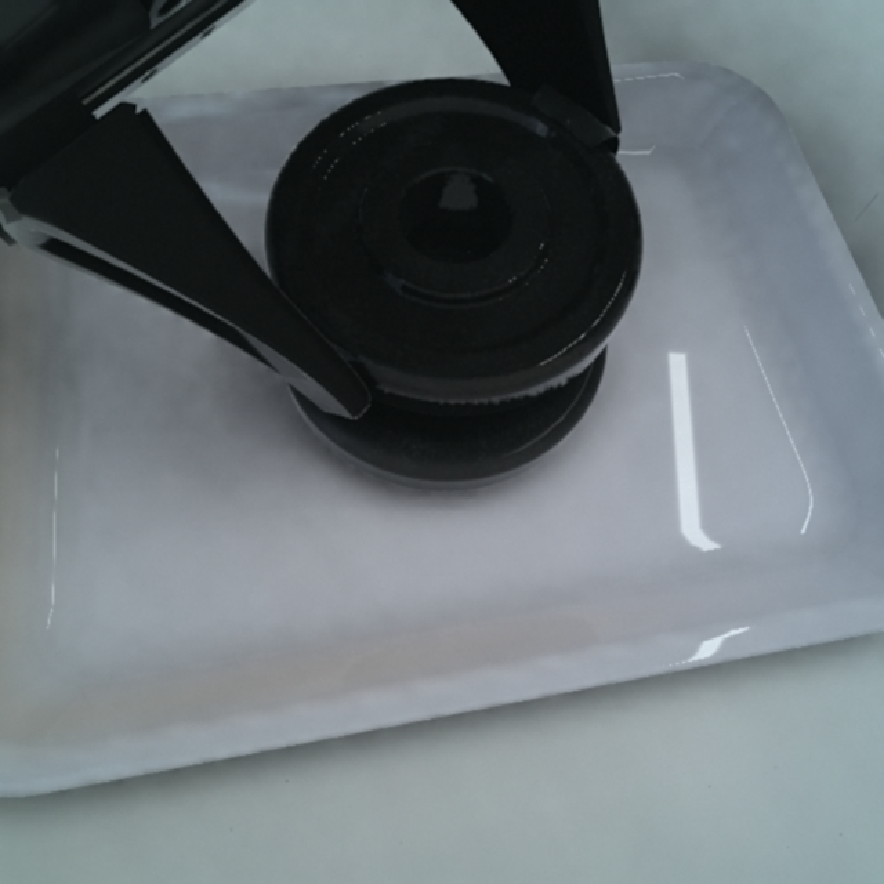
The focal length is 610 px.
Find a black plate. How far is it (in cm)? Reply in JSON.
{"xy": [554, 202], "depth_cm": 15.3}
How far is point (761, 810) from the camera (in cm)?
15.0
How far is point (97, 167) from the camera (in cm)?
9.0
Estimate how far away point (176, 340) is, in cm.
18.2
